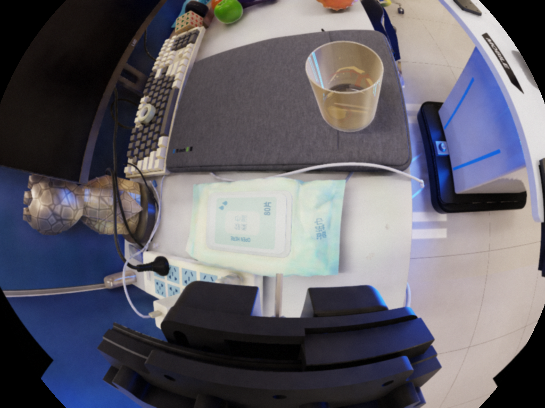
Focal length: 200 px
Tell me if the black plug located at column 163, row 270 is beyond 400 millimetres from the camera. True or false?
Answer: False
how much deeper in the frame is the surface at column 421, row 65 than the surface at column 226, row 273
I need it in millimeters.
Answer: Approximately 551 millimetres
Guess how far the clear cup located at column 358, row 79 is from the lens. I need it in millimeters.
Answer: Approximately 208 millimetres
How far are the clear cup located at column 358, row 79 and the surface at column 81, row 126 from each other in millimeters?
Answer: Approximately 415 millimetres
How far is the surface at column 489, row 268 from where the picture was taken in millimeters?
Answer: Approximately 579 millimetres
